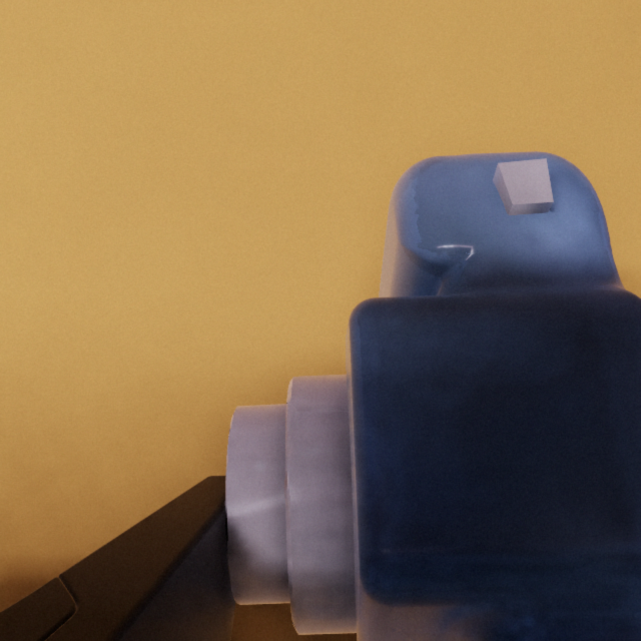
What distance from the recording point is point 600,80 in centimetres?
17.7

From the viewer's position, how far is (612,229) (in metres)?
0.161

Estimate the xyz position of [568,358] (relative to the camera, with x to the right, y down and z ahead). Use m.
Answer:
(0.024, 0.004, 0.073)

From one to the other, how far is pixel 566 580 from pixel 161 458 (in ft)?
0.296

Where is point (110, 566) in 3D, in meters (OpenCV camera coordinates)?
(-0.020, 0.024, 0.074)

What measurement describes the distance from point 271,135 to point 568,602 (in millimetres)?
128

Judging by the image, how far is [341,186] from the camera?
0.165 meters

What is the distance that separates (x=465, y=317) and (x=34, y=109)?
0.136 meters

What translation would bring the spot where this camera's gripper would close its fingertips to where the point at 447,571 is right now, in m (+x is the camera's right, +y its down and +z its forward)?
(0.001, -0.004, -0.040)

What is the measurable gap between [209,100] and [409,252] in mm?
102

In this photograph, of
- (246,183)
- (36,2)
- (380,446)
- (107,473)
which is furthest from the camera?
(36,2)

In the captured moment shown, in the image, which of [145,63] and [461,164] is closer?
[461,164]

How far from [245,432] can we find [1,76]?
12.8cm

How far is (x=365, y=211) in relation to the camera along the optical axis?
16.3cm

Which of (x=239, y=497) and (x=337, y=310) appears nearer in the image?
(x=239, y=497)

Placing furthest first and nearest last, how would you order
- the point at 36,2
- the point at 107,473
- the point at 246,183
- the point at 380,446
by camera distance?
the point at 36,2 > the point at 246,183 > the point at 107,473 > the point at 380,446

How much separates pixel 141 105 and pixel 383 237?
0.065 m

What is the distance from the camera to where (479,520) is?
0.068 m

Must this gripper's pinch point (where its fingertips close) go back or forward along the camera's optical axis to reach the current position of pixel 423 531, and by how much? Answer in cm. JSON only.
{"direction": "back", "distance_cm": 3.9}

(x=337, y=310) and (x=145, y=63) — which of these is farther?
(x=145, y=63)

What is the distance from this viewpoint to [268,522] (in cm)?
9.0

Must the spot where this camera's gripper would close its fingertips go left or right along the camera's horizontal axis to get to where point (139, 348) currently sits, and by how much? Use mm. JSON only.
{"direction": "left", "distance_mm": 46}

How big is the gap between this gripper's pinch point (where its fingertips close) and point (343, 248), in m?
0.067

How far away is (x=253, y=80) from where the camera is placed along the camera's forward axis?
17.7cm

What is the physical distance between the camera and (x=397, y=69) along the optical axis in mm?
178

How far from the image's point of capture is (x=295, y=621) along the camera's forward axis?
0.092m

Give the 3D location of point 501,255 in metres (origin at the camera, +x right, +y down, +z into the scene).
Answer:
(0.020, -0.007, 0.084)
